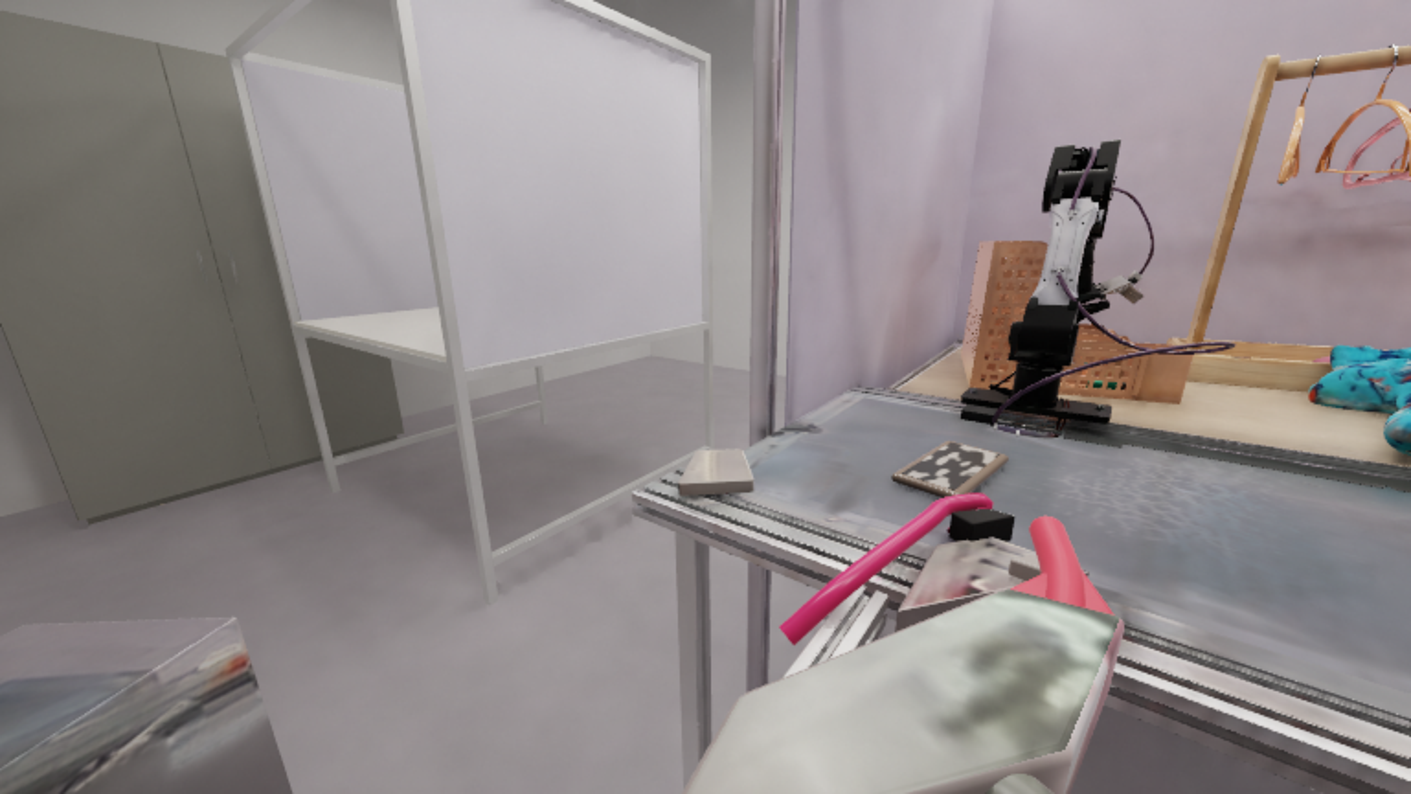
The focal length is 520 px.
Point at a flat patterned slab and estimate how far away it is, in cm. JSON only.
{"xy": [948, 469], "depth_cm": 61.5}
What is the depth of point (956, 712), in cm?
17.7
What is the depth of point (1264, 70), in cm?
92.6
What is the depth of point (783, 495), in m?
0.582
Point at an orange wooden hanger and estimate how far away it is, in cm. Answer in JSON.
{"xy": [1404, 116], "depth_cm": 79.7}
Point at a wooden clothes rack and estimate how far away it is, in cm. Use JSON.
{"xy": [1266, 374], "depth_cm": 97.0}
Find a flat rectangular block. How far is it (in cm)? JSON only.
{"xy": [721, 471], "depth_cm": 60.8}
